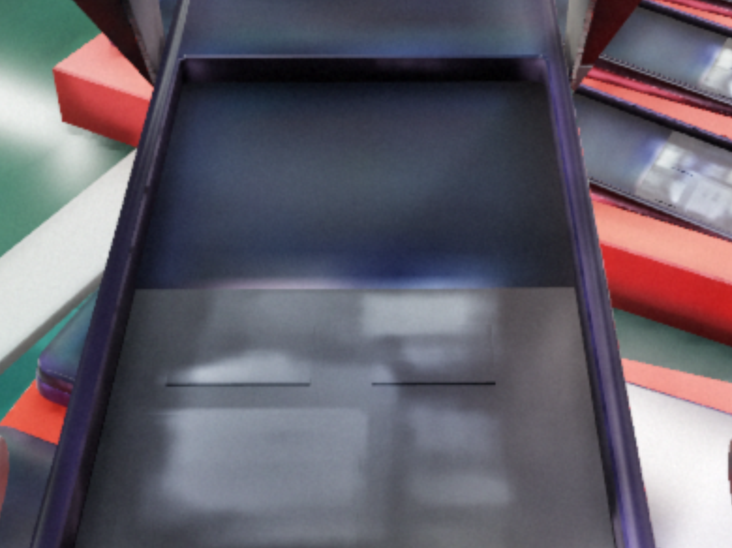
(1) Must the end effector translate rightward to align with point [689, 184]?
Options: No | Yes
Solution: Yes
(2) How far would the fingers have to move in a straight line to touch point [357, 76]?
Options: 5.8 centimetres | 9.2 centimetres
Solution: 5.8 centimetres
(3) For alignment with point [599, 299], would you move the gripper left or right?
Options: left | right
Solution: right
